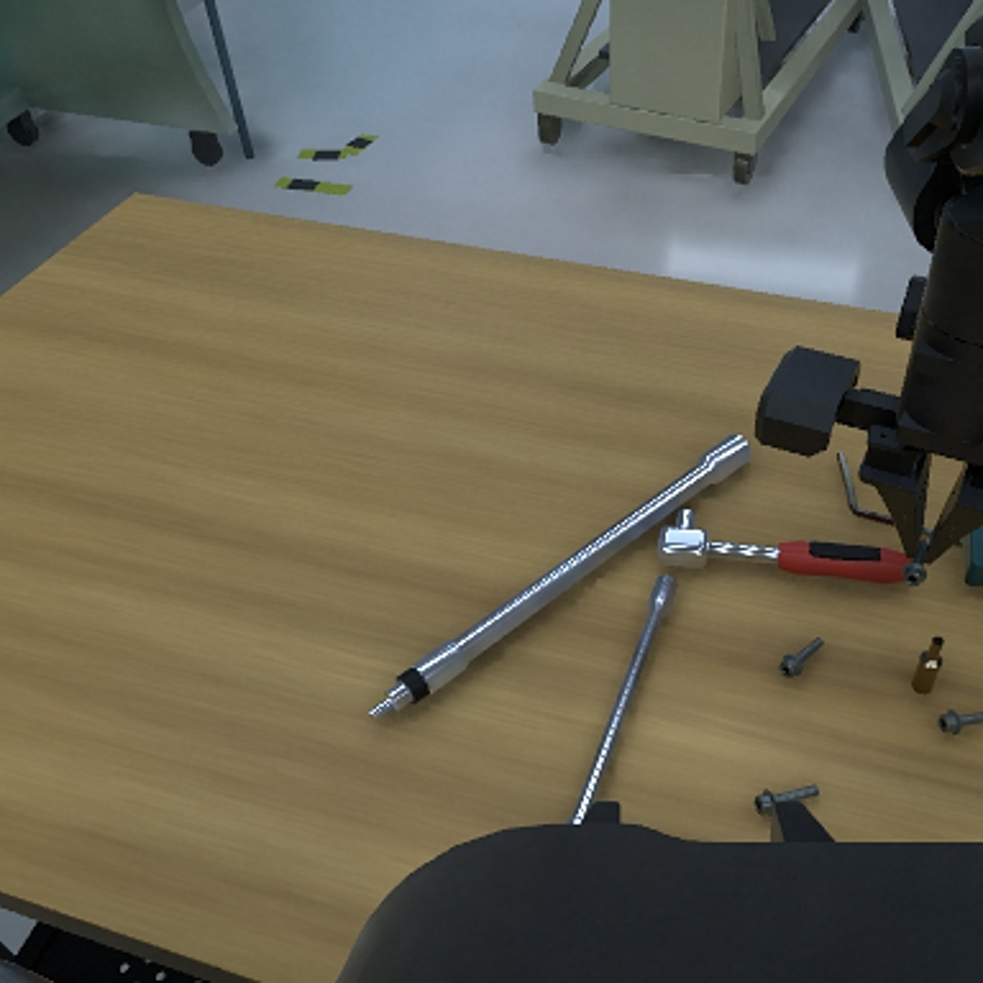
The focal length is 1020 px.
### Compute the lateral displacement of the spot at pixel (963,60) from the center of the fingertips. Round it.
right 0.12m

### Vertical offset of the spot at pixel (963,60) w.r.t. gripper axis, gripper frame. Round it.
up 0.10m

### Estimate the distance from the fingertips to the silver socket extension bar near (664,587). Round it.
approximately 0.44m

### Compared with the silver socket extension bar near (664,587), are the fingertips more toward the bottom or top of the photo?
bottom

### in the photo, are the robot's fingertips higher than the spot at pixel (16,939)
yes

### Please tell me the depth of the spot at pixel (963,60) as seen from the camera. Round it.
approximately 0.38m

